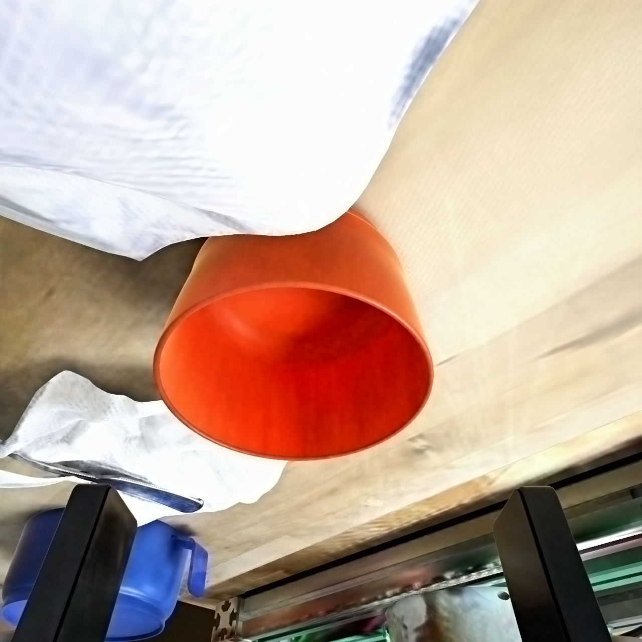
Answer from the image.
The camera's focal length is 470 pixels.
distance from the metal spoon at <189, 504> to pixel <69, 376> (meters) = 0.120
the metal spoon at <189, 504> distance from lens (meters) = 0.270
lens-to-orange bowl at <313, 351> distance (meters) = 0.177
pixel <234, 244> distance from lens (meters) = 0.118
